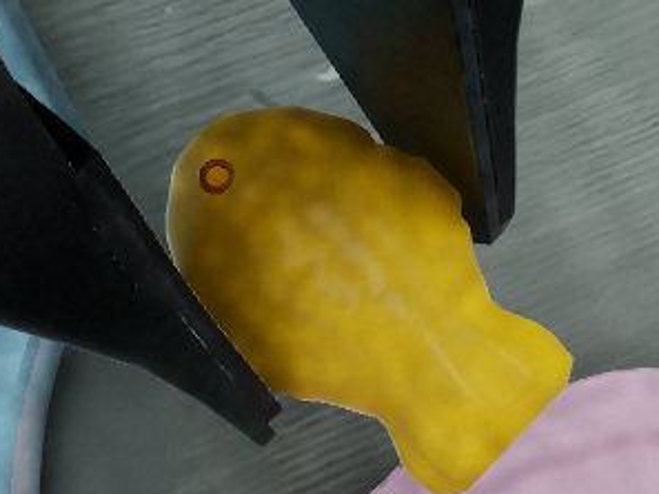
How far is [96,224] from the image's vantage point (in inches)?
4.05

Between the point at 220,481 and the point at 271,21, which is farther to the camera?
the point at 271,21

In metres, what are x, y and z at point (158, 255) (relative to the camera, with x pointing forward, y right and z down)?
(0.112, -0.016, 0.001)

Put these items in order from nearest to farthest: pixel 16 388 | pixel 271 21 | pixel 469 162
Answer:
pixel 469 162
pixel 16 388
pixel 271 21

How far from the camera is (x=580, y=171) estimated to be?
9.71 inches

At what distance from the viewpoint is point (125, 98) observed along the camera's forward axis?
0.25 metres

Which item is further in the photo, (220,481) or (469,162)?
(220,481)

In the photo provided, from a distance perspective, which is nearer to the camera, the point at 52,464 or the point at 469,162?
the point at 469,162

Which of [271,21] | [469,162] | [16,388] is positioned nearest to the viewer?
[469,162]

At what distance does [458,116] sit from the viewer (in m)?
0.14

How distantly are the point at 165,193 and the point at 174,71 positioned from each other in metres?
0.03

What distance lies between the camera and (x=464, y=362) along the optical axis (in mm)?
148

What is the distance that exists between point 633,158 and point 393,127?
0.10m

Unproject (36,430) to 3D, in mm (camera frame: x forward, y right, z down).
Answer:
(223, -56, 35)

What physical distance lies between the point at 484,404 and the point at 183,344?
4.3 centimetres

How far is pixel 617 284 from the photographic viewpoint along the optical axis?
241mm

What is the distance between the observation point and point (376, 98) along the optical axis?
162 millimetres

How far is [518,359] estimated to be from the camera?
14.9 centimetres

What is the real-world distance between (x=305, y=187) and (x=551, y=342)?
39 millimetres

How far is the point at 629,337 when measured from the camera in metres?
0.24

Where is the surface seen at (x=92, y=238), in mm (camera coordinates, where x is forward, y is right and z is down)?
(105, -21, -1)

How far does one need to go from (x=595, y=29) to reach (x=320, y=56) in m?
0.06

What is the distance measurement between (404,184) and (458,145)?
0.01 meters
